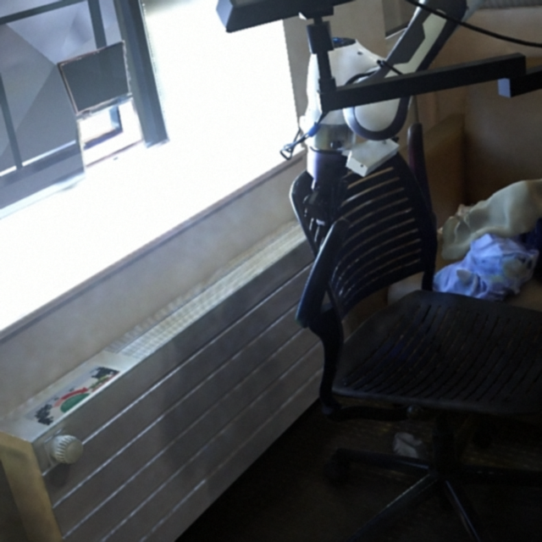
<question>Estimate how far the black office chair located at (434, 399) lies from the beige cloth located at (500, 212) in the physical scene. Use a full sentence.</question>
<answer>The direct distance between the beige cloth located at (500, 212) and the black office chair located at (434, 399) works out to 68 centimetres.</answer>
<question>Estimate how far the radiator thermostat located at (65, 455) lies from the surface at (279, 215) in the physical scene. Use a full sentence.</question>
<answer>The direct distance between the surface at (279, 215) and the radiator thermostat located at (65, 455) works out to 100 centimetres.</answer>
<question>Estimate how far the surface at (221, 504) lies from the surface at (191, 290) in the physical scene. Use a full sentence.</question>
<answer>The direct distance between the surface at (191, 290) and the surface at (221, 504) works out to 61 centimetres.</answer>
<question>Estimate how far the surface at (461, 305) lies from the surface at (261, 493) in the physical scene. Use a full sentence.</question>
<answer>The direct distance between the surface at (261, 493) and the surface at (461, 305) works out to 74 centimetres.</answer>
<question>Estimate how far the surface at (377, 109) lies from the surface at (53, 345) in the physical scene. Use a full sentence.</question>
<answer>The direct distance between the surface at (53, 345) and the surface at (377, 109) works out to 84 centimetres.</answer>
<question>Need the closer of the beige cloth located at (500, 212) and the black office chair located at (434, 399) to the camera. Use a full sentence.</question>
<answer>Comparing the beige cloth located at (500, 212) and the black office chair located at (434, 399), the smaller distance from the camera belongs to the black office chair.</answer>
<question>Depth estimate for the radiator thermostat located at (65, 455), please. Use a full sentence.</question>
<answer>From the viewpoint of this photo, the radiator thermostat located at (65, 455) is 161 centimetres away.</answer>
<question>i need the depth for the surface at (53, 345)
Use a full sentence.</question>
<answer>From where the picture was taken, the surface at (53, 345) is about 180 centimetres away.</answer>
